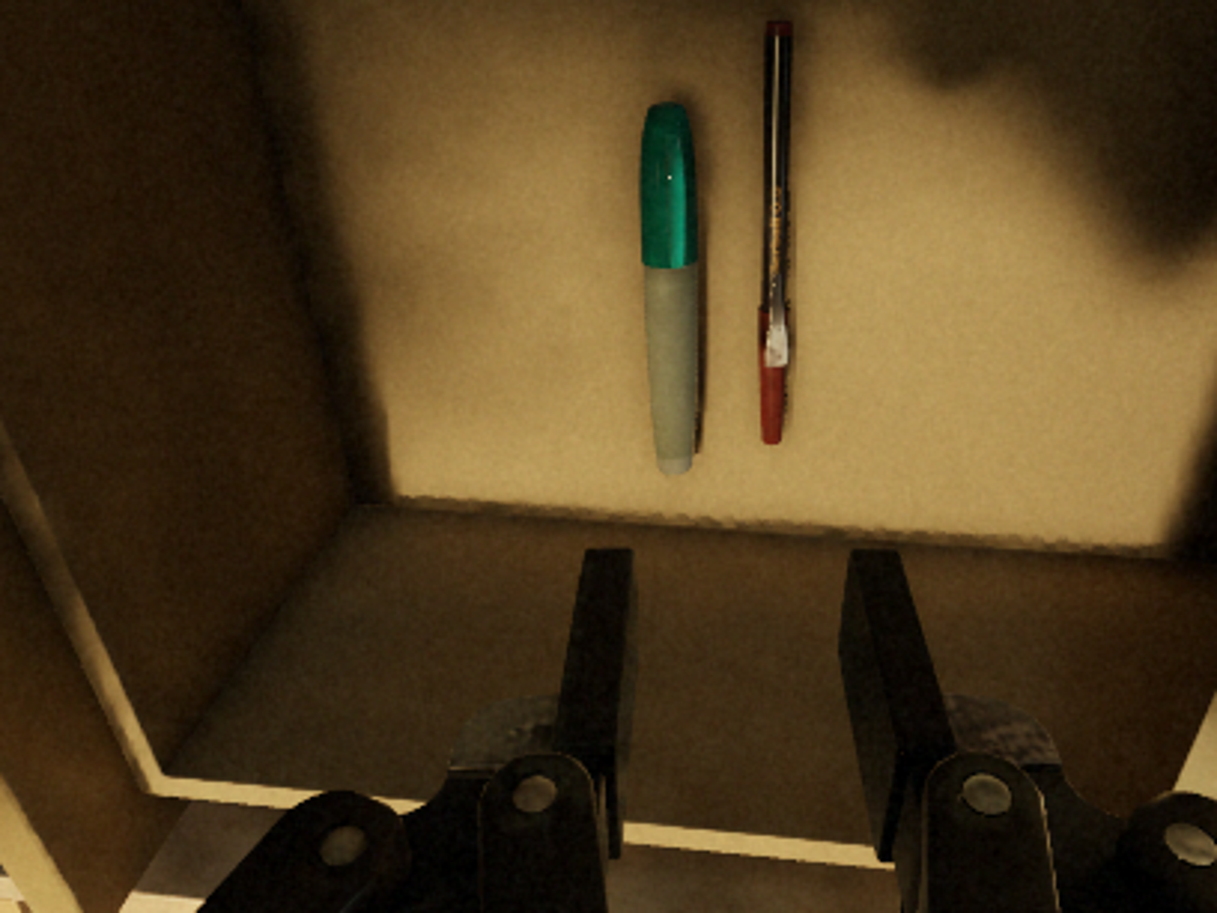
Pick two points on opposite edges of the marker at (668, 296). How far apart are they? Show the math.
True size ≈ 13.6 cm
Edges: (668, 102), (668, 473)
Size in pixels = 473 - 102 = 371 px
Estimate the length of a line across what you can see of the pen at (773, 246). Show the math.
True size ≈ 14.8 cm
Edges: (770, 443), (778, 18)
Size in pixels = √((778 - 770)² + (443 - 18)²) = 425 px
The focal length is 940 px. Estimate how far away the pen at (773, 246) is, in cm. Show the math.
Depth = focal length · true size / size in pixels = 940 · 14.8 / 425 = 32.7 cm
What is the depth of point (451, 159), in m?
0.328
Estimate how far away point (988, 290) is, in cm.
33.2
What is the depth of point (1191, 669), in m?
0.332
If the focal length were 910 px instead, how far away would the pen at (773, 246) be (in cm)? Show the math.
Depth = focal length · true size / size in pixels = 910 · 14.8 / 425 = 31.7 cm
